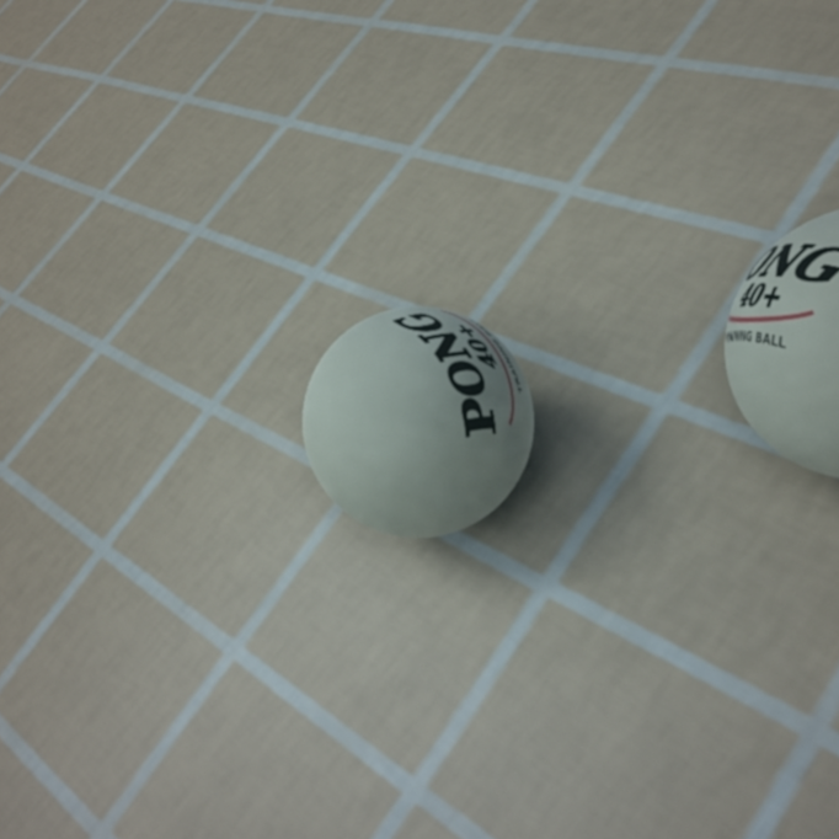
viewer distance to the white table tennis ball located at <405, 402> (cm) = 15.3
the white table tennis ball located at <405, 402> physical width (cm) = 3.8
